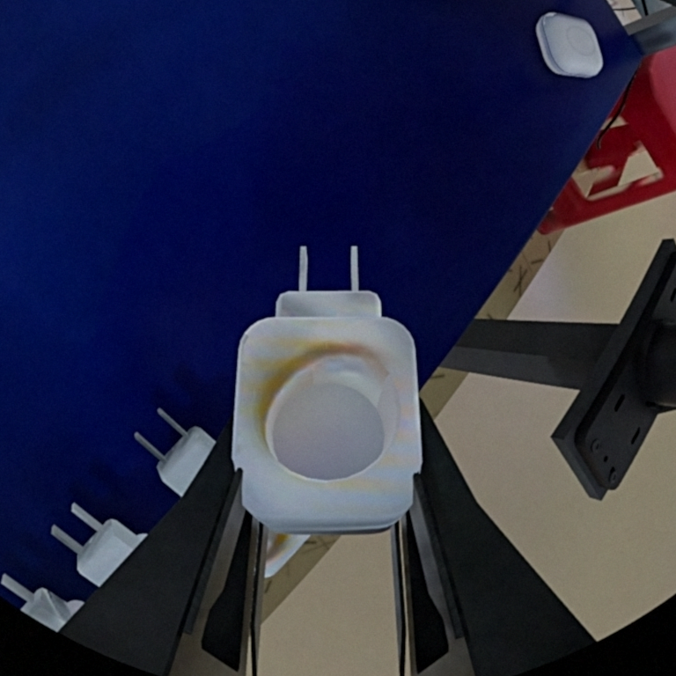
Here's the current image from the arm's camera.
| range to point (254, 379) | 0.096 m |
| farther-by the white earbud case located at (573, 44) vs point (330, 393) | 0.175 m |
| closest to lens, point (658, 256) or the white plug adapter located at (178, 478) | the white plug adapter located at (178, 478) |
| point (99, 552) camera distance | 0.183 m |
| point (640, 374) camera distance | 0.330 m |
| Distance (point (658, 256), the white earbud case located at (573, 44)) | 0.188 m |
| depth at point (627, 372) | 0.329 m |
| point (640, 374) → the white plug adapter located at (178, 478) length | 0.310 m |
